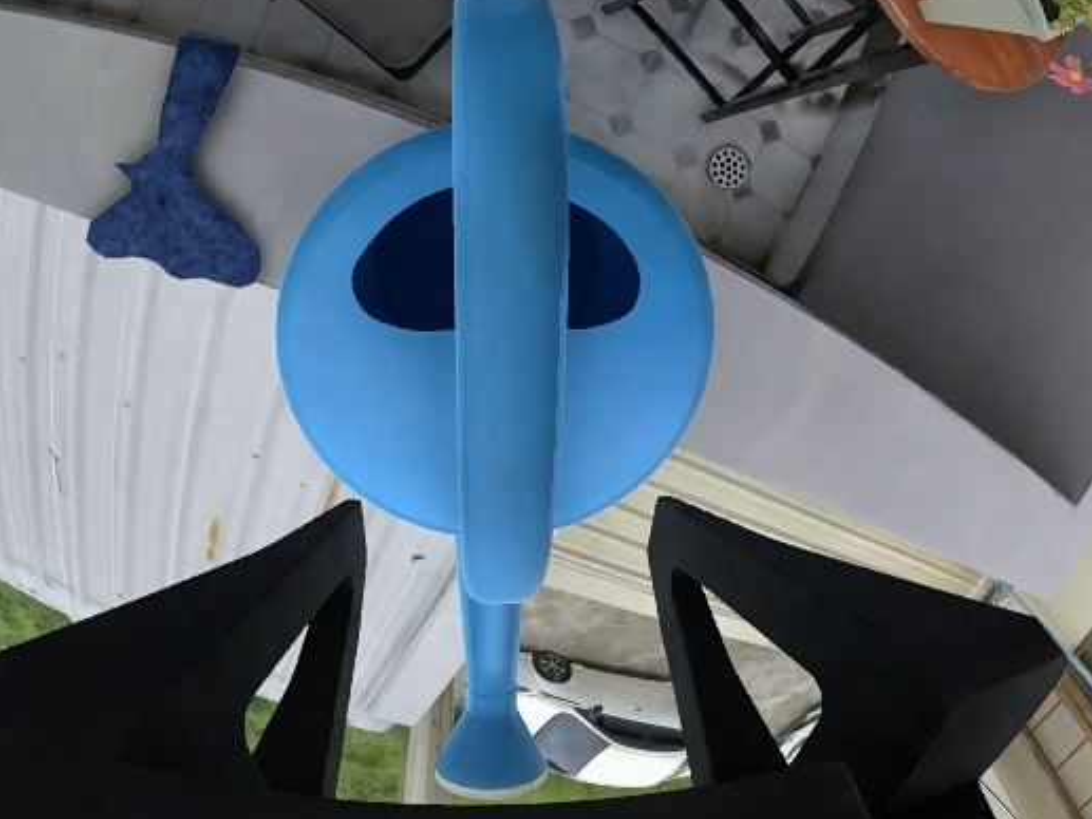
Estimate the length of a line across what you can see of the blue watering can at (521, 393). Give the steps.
True span: about 12.4 cm
Endpoints: (279, 293), (669, 454)
Apparent span = sqrt((669 - 279)^2 + (454 - 293)^2) = 422 px
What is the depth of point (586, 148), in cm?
14.4
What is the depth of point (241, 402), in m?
1.397
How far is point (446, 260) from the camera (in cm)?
27.7
